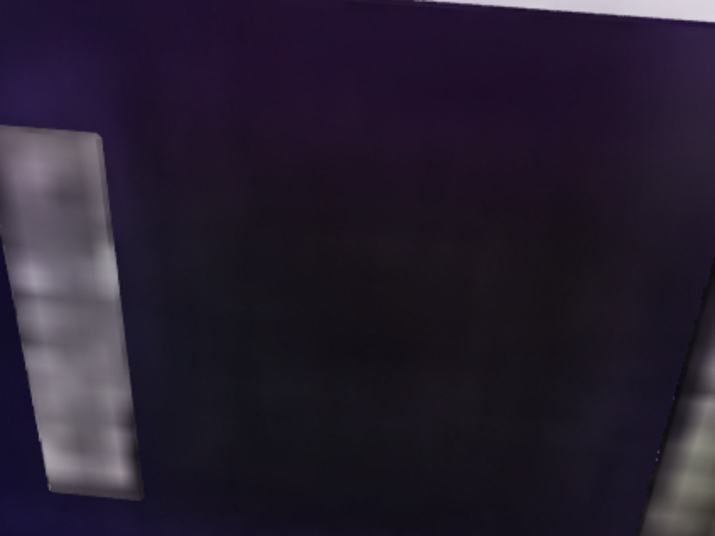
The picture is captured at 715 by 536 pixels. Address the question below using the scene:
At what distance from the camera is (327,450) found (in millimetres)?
72

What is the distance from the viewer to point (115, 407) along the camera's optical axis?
72mm

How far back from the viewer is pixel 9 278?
0.067 m

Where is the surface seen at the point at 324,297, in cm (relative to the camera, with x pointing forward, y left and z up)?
(6.5, 0.2, -0.2)

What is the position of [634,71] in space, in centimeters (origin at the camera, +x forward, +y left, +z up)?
(5.4, -1.8, 1.3)

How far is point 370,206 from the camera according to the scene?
6.1 cm

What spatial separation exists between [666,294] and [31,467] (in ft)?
0.184

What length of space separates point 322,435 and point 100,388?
19 millimetres

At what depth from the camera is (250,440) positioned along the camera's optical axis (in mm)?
73

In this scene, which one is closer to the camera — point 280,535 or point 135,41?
point 135,41

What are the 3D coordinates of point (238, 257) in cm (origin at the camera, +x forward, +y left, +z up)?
(6.4, 0.9, 0.1)

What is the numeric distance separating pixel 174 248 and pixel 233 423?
0.017 meters

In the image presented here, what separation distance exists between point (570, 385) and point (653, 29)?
2.8 cm

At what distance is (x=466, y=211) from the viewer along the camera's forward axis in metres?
0.060

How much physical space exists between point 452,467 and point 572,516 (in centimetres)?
1.2

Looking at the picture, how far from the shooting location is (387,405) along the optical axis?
6.9cm

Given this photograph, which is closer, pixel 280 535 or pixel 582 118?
pixel 582 118

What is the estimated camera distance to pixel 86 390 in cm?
7.1

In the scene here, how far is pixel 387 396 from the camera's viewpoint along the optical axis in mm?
69
